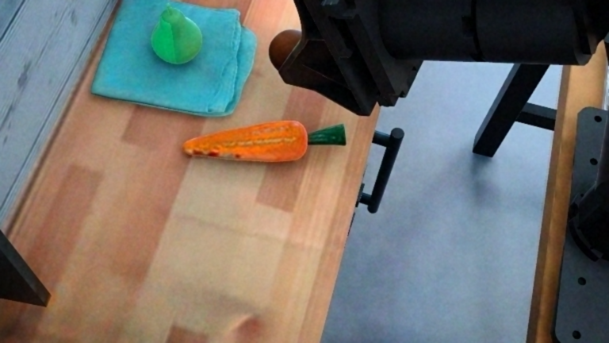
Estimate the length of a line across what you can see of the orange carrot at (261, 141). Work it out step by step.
Real size ~ 12.8 cm
Edges: (181, 147), (345, 136)
Size in pixels = sqrt((345 - 181)**2 + (147 - 136)**2) = 164 px
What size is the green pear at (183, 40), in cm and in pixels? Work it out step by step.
Real size ~ 4.0 cm
Edges: (155, 26), (200, 49)
Size in pixels = sqrt((200 - 155)**2 + (49 - 26)**2) = 51 px
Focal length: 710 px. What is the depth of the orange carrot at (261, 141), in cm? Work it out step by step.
Depth = focal length * real size / size in pixels = 710 * 12.8 / 164 = 55.4 cm
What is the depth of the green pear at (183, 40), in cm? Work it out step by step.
Depth = focal length * real size / size in pixels = 710 * 4.0 / 51 = 55.7 cm
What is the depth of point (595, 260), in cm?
51.7
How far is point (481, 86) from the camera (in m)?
1.237
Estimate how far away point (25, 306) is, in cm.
50.8
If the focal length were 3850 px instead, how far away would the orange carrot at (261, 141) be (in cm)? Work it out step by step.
Depth = focal length * real size / size in pixels = 3850 * 12.8 / 164 = 300.5 cm
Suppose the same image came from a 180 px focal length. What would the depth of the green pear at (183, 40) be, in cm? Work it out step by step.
Depth = focal length * real size / size in pixels = 180 * 4.0 / 51 = 14.1 cm
